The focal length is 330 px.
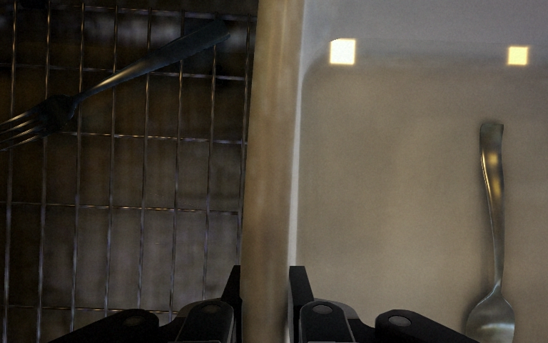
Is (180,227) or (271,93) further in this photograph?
(180,227)

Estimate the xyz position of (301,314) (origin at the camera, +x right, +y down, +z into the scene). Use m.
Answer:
(0.007, 0.037, 0.086)

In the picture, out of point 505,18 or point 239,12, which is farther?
point 239,12

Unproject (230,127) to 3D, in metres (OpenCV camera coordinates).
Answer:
(-0.039, -0.040, 0.304)

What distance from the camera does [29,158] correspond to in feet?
0.97

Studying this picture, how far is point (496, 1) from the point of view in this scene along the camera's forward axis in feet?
0.64

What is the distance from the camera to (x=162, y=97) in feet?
0.97

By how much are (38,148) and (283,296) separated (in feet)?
0.96

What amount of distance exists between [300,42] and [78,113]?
0.786 ft

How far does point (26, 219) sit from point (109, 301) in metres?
0.10

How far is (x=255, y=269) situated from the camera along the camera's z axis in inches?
3.79

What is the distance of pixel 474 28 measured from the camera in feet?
0.73

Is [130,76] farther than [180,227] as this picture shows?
No

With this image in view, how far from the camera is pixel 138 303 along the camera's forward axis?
275mm

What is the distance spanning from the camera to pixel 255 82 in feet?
0.32

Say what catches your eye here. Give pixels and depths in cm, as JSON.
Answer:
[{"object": "metal sink grid", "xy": [215, 72], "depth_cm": 27.5}, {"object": "fork", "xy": [53, 119], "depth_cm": 26.8}]

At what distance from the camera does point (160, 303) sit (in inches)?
12.14

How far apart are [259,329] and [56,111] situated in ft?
0.85
